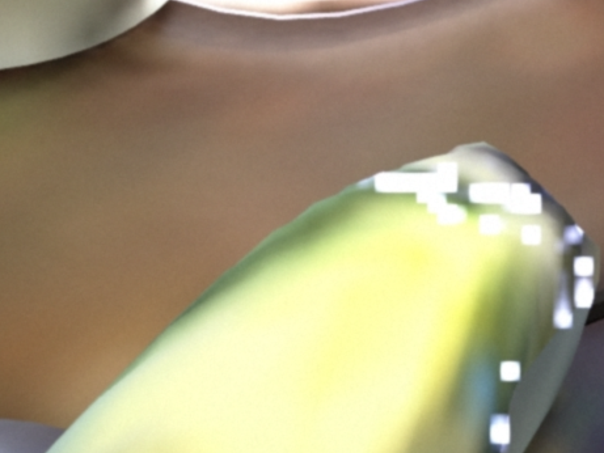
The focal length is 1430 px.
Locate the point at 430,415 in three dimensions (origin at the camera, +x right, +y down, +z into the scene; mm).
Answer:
(16, 24, 183)

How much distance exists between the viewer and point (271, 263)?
0.635 feet

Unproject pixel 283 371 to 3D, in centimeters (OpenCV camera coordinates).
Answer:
(-0.2, 1.8, 18.1)

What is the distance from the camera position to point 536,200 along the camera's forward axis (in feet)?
0.722

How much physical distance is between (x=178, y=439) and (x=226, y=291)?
24 mm

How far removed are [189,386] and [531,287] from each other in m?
0.054

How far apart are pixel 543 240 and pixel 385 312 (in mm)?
35

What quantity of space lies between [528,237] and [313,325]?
0.041 meters

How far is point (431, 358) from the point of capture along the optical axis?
187 millimetres

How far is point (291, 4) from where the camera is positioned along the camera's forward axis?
0.312m

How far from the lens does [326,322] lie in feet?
0.609

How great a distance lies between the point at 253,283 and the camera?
0.191 metres

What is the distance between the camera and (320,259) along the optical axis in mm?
193

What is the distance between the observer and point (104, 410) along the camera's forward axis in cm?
18.1

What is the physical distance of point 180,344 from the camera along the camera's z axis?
18.5 cm

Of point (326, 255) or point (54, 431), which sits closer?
point (326, 255)

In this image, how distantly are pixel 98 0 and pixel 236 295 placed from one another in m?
0.131

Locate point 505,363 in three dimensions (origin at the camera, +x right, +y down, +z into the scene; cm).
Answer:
(2.8, 1.9, 19.4)

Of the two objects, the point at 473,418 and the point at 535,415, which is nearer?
the point at 473,418

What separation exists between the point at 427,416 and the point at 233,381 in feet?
0.083
